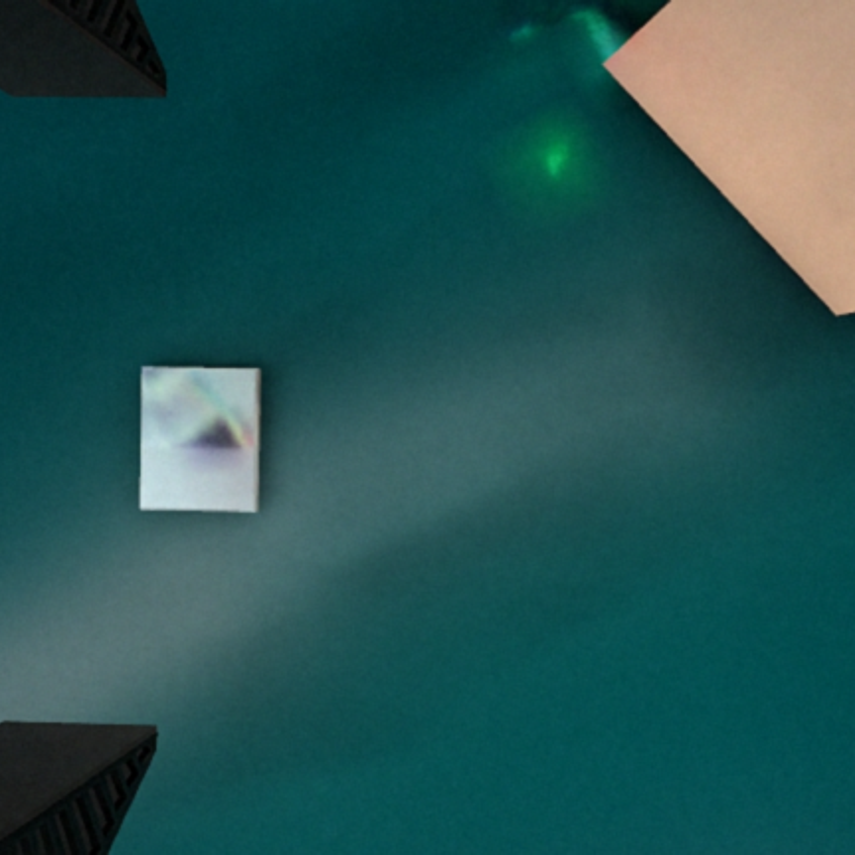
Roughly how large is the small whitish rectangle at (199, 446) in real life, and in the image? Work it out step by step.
True size ≈ 3.4 cm
Endpoints: (198, 510), (201, 368)
Size in the image = sqrt((201 - 198)^2 + (510 - 368)^2) = 142 px
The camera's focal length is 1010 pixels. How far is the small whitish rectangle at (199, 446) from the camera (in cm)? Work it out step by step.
Depth = focal length * true size / size in the image = 1010 * 3.4 / 142 = 24.2 cm
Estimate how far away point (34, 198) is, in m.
0.245
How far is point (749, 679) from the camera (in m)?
0.239
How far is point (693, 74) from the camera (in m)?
0.213
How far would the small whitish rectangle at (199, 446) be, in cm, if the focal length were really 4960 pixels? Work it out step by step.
Depth = focal length * true size / size in the image = 4960 * 3.4 / 142 = 118.8 cm
